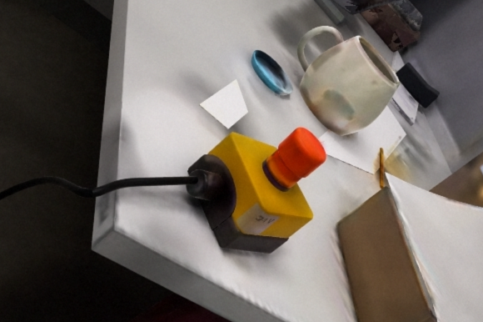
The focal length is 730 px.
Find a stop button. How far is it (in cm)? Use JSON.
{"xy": [256, 200], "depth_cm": 59.6}
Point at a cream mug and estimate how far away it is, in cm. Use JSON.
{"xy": [341, 78], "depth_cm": 96.4}
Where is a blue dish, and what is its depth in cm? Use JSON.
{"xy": [266, 69], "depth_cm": 95.8}
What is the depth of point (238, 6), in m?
1.043
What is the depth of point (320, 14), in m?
1.382
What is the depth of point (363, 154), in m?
1.046
